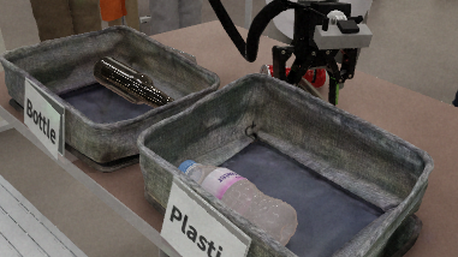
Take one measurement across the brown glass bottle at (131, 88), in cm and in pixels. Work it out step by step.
True size ~ 4.9 cm
Edges: (126, 98), (140, 72)
Size in the image = sqrt((140 - 126)**2 + (98 - 72)**2) = 30 px
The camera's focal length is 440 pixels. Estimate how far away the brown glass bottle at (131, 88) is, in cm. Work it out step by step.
Depth = focal length * true size / size in the image = 440 * 4.9 / 30 = 71.9 cm
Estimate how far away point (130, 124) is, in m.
0.574
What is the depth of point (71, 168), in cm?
60.8
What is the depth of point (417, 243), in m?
0.529
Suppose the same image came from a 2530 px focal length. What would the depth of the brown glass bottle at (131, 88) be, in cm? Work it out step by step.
Depth = focal length * true size / size in the image = 2530 * 4.9 / 30 = 413.2 cm
